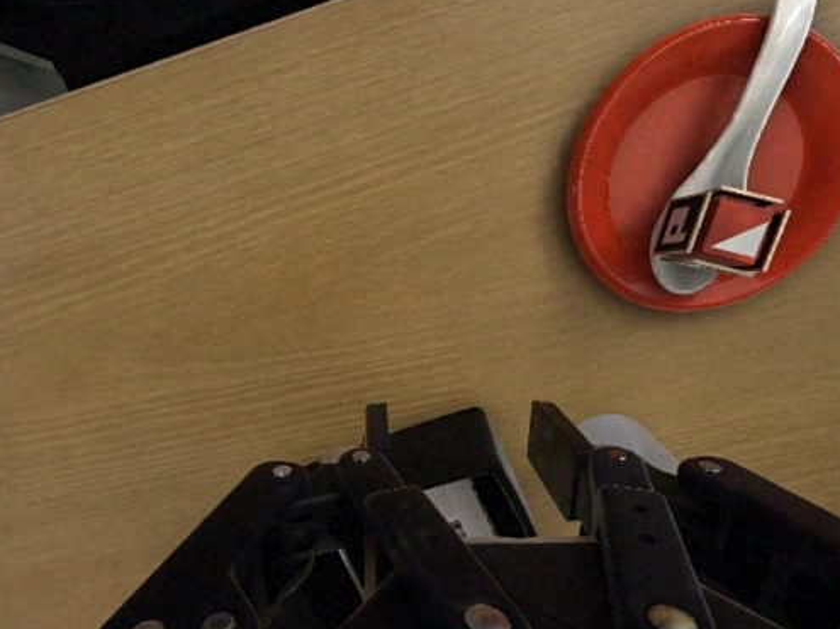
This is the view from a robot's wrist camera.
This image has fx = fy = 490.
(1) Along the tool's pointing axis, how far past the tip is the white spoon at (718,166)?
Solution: About 104 millimetres
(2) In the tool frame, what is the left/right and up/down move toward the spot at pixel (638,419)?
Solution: Right 133 millimetres / down 51 millimetres
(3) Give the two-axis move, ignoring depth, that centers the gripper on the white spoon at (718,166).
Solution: Right 140 millimetres / up 91 millimetres
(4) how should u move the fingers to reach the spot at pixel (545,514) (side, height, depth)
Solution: Right 85 millimetres / down 121 millimetres / forward 124 millimetres
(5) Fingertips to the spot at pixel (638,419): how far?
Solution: About 186 millimetres
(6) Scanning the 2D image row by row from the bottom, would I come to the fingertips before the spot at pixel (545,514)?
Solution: No
